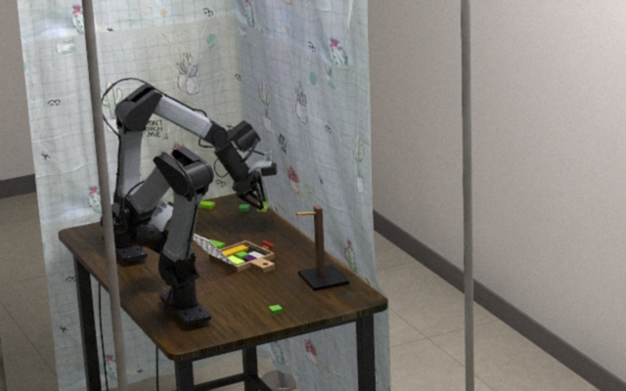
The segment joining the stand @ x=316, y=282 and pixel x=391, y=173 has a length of 7 feet.
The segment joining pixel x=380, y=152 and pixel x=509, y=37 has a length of 4 feet.
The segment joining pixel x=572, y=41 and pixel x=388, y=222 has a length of 5 feet.
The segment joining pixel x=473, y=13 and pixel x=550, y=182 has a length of 2 feet.
